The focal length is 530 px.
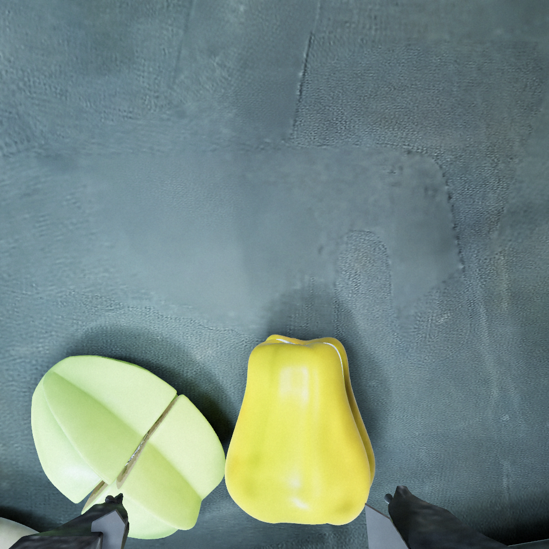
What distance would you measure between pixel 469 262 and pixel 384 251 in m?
0.031

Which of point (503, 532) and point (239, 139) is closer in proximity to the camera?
point (239, 139)

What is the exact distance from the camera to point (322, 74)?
0.582ft

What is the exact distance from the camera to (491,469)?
0.212 metres

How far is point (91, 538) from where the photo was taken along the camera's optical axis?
3.80 inches

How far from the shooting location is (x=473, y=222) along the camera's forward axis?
0.189m

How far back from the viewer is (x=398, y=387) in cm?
20.4

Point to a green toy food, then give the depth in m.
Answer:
[99, 406], 0.178 m

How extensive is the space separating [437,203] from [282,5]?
0.279ft

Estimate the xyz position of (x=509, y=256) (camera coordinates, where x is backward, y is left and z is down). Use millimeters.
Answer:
(-191, -86, -7)

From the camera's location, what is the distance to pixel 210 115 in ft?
0.592

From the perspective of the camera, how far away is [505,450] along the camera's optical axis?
0.210m

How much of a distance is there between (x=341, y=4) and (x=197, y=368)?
138mm

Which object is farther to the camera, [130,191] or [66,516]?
[66,516]

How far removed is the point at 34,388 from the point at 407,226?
15.4 centimetres

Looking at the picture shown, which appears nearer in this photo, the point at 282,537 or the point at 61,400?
the point at 61,400

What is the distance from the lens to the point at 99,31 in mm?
174

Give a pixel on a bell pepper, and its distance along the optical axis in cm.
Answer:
[306,445], 16.1 cm

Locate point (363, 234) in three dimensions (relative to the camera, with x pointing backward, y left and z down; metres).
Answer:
(-0.190, -0.032, -0.015)
